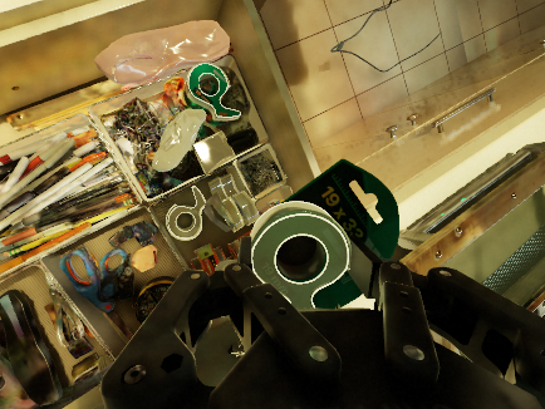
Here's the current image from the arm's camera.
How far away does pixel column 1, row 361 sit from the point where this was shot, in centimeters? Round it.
30 centimeters from the camera.
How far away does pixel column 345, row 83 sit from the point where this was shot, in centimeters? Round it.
140 centimeters from the camera.
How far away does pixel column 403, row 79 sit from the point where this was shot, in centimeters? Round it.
156 centimeters from the camera.
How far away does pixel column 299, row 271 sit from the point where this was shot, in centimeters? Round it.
17 centimeters from the camera.
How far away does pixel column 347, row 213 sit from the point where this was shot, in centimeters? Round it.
17 centimeters from the camera.
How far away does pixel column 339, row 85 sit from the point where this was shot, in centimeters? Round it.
139 centimeters from the camera.
